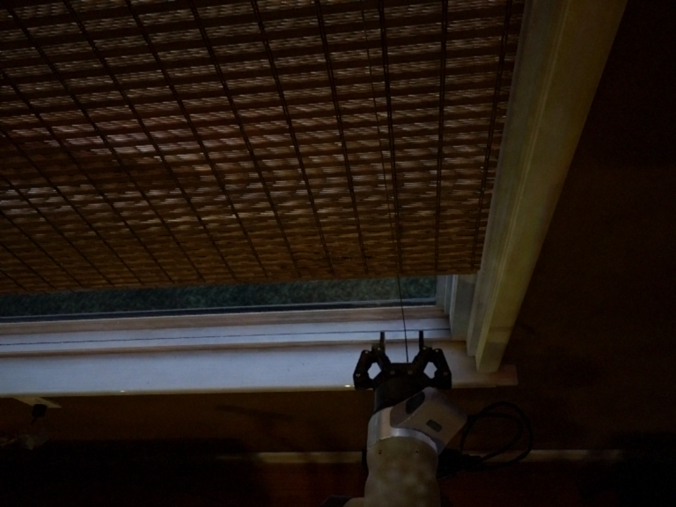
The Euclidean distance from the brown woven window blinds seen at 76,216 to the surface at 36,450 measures 65.9 inches.
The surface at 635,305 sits 32.9 inches from the camera.
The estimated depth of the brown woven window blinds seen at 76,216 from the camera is 27.9 inches.
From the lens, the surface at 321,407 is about 54.7 inches away.
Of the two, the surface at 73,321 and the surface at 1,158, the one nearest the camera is the surface at 1,158.
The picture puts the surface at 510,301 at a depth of 31.1 inches.
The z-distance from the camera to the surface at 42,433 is 62.0 inches.
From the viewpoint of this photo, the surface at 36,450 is 78.3 inches away.
